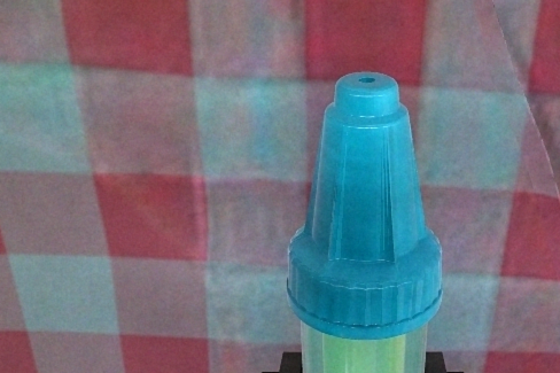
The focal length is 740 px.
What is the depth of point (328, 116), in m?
0.127
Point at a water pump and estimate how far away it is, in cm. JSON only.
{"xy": [350, 300], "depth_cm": 13.3}
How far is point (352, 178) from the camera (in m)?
0.127
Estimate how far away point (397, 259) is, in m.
0.135
